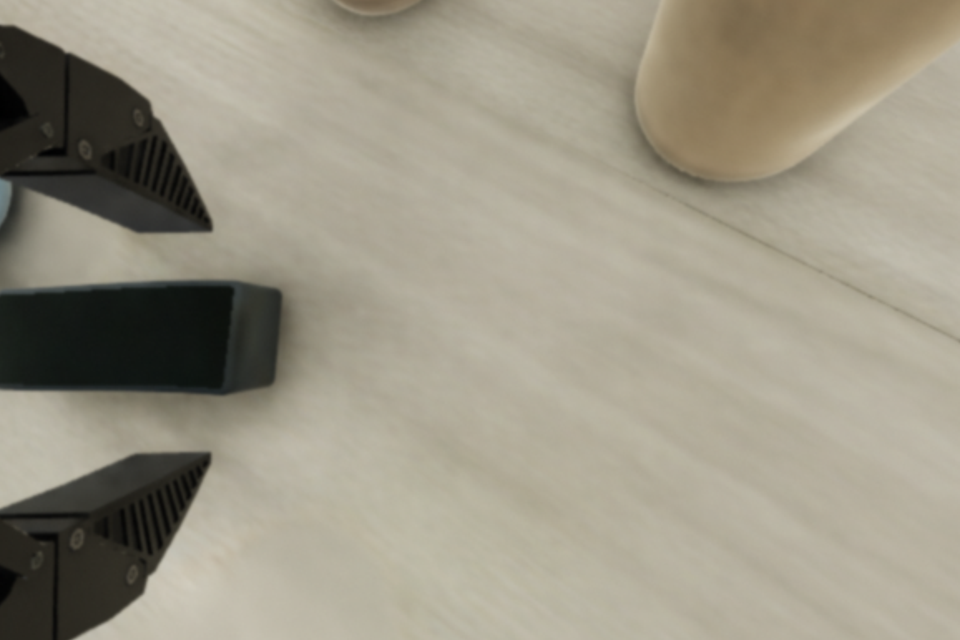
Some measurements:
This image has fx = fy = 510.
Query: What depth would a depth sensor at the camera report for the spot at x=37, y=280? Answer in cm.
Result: 25.1 cm.
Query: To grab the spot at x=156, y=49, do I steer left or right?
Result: Left.
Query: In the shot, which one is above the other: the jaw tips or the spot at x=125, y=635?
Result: The jaw tips.
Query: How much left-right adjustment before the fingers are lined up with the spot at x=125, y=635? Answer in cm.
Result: 4.3 cm left.
